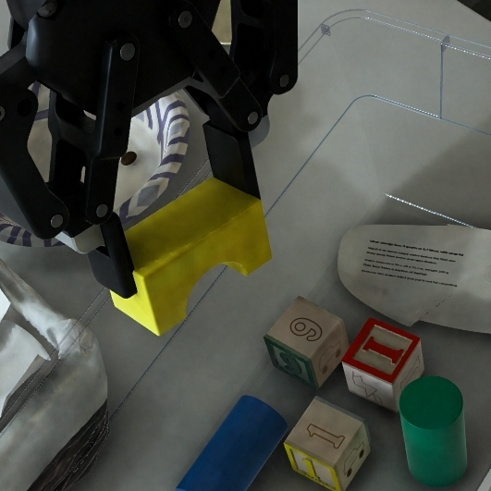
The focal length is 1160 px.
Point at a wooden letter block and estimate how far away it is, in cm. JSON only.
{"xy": [325, 427], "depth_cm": 56.2}
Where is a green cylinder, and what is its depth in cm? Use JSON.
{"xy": [428, 398], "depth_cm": 52.4}
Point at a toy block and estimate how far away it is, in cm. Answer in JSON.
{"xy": [388, 347], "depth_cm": 58.0}
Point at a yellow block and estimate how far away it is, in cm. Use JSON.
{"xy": [170, 268], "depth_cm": 43.3}
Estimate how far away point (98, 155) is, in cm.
39.2
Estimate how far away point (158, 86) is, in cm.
40.3
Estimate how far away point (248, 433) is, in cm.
57.3
